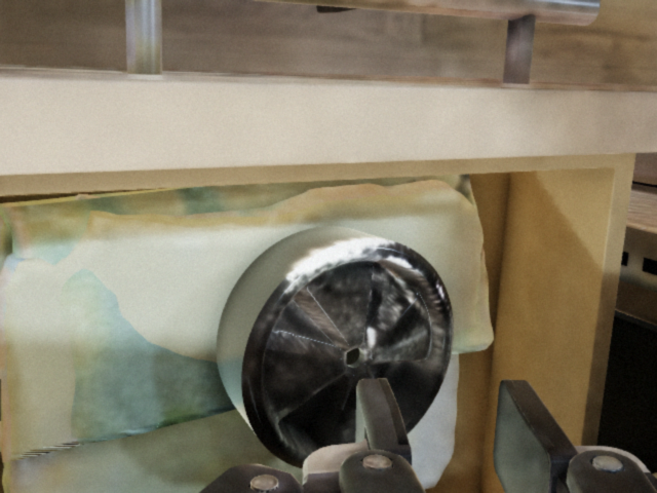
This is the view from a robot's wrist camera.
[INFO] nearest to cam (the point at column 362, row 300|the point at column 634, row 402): the point at column 362, row 300
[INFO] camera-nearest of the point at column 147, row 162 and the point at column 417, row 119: the point at column 147, row 162
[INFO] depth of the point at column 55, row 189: 18.5 cm
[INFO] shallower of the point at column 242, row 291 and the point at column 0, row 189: the point at column 0, row 189
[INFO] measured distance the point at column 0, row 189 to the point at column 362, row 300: 11.7 cm
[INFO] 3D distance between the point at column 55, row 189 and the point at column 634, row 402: 27.4 cm
